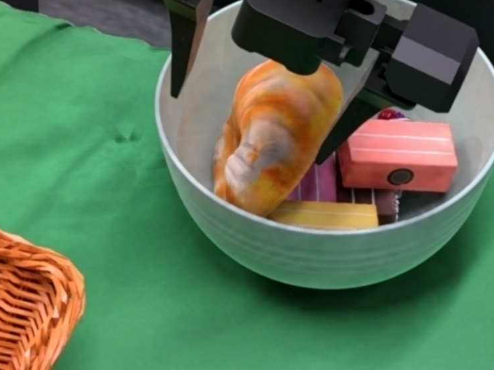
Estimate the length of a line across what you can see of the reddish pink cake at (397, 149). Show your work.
True size ≈ 4.7 cm
Edges: (396, 189), (399, 111)
Size in pixels = √((399 - 396)² + (189 - 111)²) = 78 px
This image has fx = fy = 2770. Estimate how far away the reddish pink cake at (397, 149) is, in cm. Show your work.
Depth = focal length × true size / size in pixels = 2770 × 4.7 / 78 = 166.9 cm
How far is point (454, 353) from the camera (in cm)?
156.0
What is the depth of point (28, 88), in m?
1.696
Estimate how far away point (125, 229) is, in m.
1.617
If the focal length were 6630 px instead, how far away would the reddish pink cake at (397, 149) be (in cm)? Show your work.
Depth = focal length × true size / size in pixels = 6630 × 4.7 / 78 = 399.5 cm
